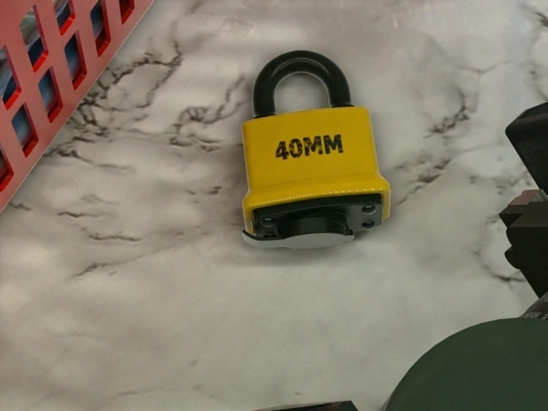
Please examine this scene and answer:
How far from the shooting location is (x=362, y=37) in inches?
23.66

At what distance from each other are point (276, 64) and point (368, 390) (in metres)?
0.117

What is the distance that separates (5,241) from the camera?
1.911 ft

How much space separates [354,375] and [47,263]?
11.2 centimetres

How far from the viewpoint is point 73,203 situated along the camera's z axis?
0.586 meters

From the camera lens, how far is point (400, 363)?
564 mm

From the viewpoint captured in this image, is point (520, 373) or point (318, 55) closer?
point (520, 373)

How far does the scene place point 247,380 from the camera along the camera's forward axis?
0.564 m

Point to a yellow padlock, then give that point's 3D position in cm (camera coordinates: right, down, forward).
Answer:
(303, 188), at (1.0, -0.6, 55.1)

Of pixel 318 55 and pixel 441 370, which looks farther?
pixel 318 55

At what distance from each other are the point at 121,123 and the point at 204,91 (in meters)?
0.032

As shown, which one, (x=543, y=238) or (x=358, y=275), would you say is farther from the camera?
(x=358, y=275)

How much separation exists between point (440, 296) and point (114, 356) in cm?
11.2

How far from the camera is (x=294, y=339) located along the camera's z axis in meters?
0.568

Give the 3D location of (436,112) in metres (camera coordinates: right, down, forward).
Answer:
(0.057, -0.033, 0.591)

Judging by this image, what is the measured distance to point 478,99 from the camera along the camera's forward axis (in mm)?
592

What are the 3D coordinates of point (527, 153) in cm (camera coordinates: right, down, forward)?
(6.4, -1.3, 42.3)

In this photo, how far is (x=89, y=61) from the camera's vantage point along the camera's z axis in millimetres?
569
